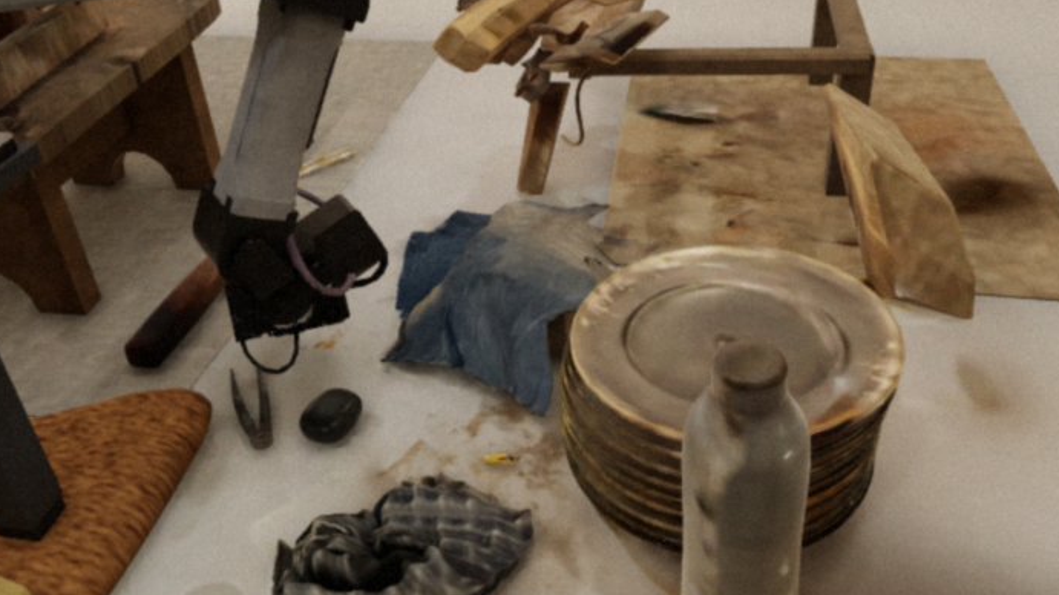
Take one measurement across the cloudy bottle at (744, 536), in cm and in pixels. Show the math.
Real span ≈ 7.5 cm
Endpoints: (683, 536), (801, 537)
Apparent span = √((801 − 683)² + (537 − 536)²) = 118 px
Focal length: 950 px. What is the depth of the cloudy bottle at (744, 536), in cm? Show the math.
Distance = focal length × real span / apparent span = 950 × 7.5 / 118 = 60.4 cm
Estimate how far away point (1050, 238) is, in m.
1.216
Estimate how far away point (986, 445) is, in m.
0.920
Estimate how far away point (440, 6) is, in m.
2.038
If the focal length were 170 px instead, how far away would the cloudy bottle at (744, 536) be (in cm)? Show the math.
Distance = focal length × real span / apparent span = 170 × 7.5 / 118 = 10.8 cm
